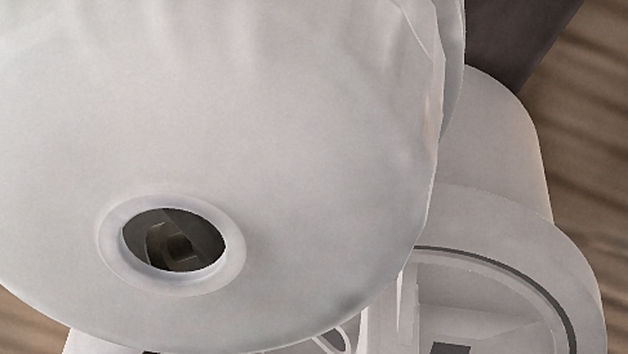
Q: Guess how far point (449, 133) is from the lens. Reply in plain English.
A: Roughly 0.151 m from the viewpoint.
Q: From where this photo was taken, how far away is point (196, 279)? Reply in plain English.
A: It's about 0.100 m away.
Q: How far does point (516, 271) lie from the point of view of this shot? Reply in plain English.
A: Somewhere near 0.138 m.
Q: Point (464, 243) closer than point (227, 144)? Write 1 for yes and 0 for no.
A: 0
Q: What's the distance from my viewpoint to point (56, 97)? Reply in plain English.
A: I'd say 0.091 m.
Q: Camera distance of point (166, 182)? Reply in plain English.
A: The camera is 0.093 m from point (166, 182).
